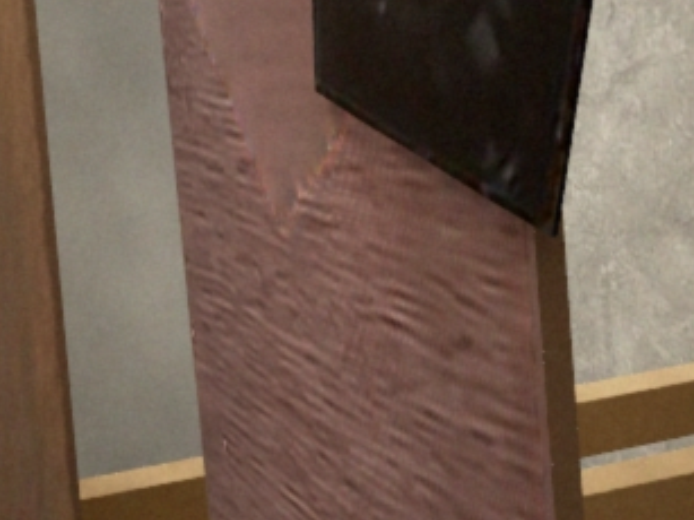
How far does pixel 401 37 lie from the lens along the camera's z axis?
0.801 ft

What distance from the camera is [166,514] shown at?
1.056 m

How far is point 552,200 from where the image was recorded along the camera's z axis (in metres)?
0.211

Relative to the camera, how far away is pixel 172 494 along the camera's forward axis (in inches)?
41.57

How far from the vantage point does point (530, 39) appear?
0.687 ft

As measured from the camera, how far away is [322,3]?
0.887ft

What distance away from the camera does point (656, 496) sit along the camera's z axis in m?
1.003

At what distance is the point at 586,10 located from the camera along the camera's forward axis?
196 millimetres

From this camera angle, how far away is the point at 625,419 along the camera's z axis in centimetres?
120.7
